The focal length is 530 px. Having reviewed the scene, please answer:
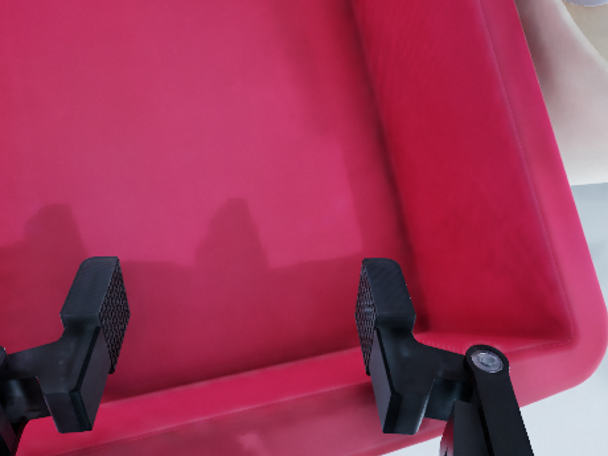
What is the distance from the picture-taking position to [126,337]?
0.16 metres

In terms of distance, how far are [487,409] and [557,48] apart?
94 millimetres

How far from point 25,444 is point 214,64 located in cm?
13.5

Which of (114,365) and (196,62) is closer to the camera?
(114,365)

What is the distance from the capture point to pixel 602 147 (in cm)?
15.4

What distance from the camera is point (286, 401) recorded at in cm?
10.7

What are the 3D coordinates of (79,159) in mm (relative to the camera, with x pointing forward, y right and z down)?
(171, -75, -23)

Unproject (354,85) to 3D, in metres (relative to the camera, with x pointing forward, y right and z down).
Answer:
(0.199, 0.019, -0.054)

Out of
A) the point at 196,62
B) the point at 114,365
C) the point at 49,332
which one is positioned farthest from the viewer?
the point at 196,62

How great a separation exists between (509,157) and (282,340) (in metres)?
0.09

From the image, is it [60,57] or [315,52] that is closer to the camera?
[60,57]

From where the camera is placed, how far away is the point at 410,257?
19.0 cm

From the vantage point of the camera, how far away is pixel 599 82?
5.23 inches

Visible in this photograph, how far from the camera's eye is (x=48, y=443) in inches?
4.30

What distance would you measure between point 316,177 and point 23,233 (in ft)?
0.33

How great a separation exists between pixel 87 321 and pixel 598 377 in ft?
0.61

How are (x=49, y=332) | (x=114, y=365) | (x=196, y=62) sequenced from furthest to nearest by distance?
(x=196, y=62) > (x=49, y=332) > (x=114, y=365)

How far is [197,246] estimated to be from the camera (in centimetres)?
17.5

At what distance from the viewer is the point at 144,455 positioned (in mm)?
98

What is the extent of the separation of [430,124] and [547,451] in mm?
124

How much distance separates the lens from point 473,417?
0.292ft

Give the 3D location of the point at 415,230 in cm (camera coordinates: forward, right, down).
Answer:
(18.5, 3.8, 0.1)
